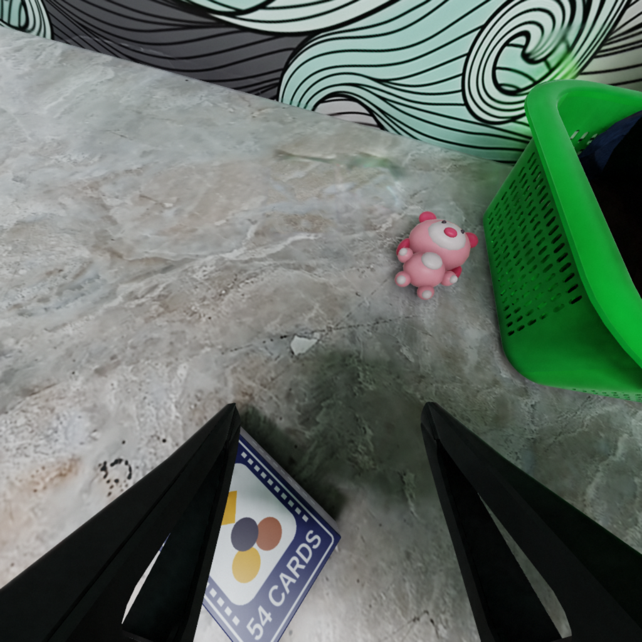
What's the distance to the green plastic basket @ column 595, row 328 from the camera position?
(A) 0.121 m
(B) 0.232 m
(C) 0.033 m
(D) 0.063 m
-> (A) 0.121 m
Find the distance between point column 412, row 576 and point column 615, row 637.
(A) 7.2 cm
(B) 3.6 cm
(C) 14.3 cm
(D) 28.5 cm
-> (C) 14.3 cm
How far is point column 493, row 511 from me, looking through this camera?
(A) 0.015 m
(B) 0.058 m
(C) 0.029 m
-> (B) 0.058 m
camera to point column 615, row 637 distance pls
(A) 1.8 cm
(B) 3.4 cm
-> (B) 3.4 cm
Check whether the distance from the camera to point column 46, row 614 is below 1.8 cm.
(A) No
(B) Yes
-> (A) No
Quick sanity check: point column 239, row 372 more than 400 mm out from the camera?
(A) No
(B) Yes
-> (A) No
